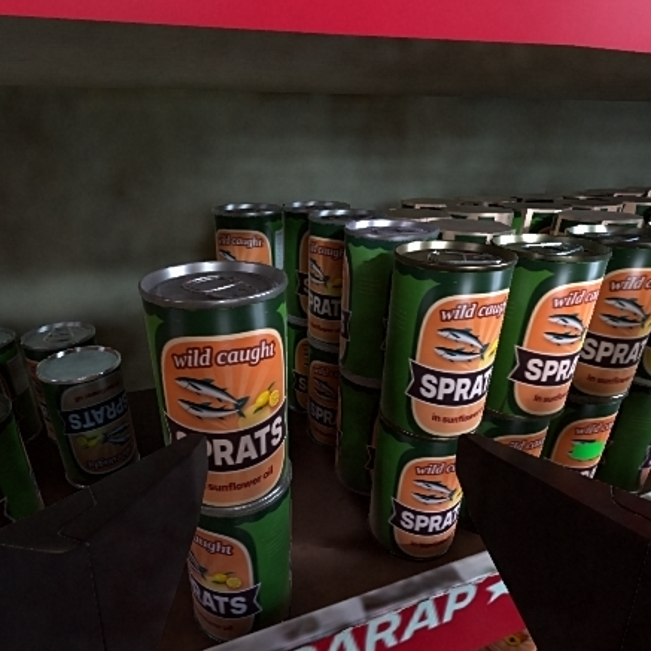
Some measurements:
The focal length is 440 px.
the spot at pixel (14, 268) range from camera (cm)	35
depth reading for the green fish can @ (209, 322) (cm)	14
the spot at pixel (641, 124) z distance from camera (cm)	57
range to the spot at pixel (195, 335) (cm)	14
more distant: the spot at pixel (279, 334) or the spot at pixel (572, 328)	spot at pixel (572, 328)
